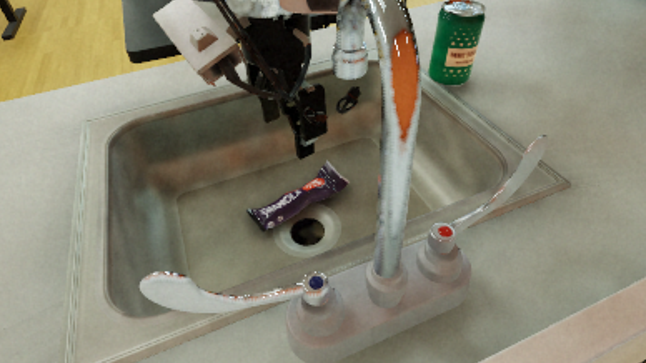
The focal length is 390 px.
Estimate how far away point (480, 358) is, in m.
0.280
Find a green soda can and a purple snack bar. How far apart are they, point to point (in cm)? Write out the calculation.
Green soda can: pixel (453, 17), depth ≈ 48.6 cm
Purple snack bar: pixel (267, 217), depth ≈ 51.5 cm
Difference across the image ≈ 34.4 cm
Depth difference = 51.5 − 48.6 = 2.9 cm
Straight-line distance = √(difference across the image² + depth difference²) = √(34.4² + 2.9²) = 34.5 cm
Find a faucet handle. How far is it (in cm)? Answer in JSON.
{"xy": [173, 290], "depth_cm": 23.2}
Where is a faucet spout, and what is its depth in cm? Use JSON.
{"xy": [395, 132], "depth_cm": 18.5}
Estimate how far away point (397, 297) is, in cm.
27.4
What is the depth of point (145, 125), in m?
0.545
